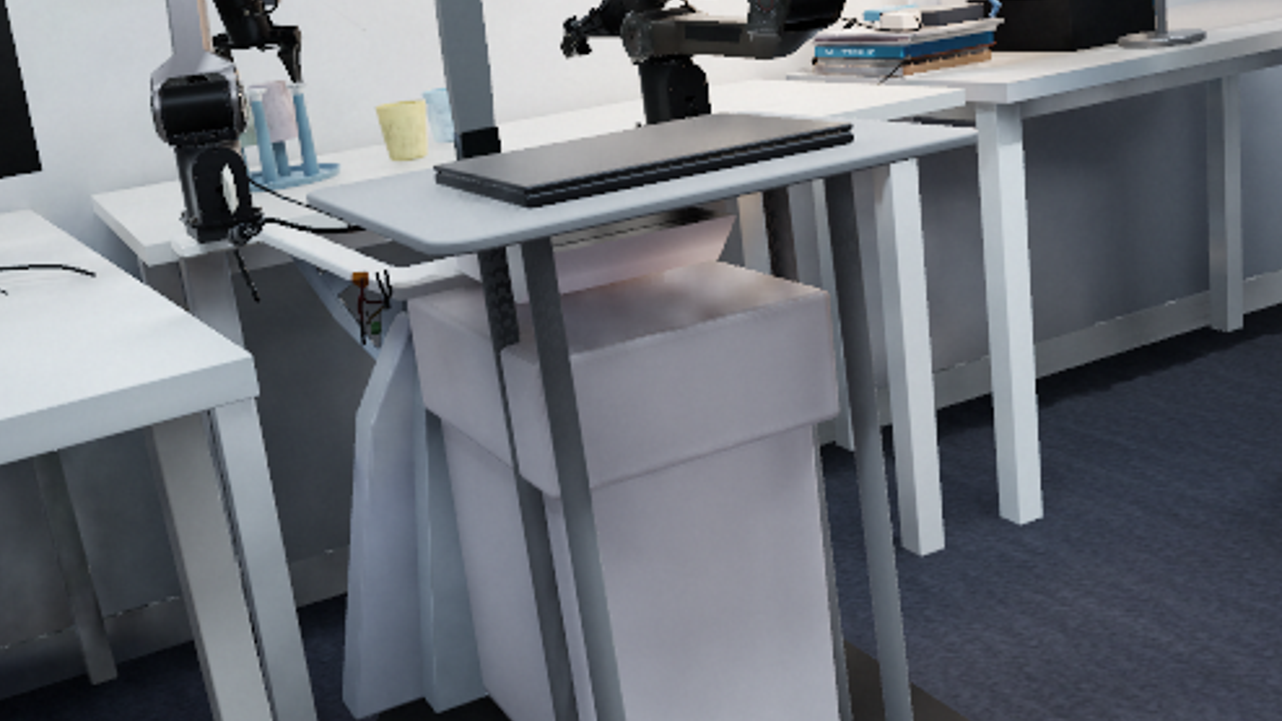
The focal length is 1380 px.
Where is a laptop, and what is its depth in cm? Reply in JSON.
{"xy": [777, 136], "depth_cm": 120.3}
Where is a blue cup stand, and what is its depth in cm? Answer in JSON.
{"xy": [315, 169], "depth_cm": 197.4}
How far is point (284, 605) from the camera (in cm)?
177.9
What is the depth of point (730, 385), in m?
1.255
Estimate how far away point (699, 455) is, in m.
1.252
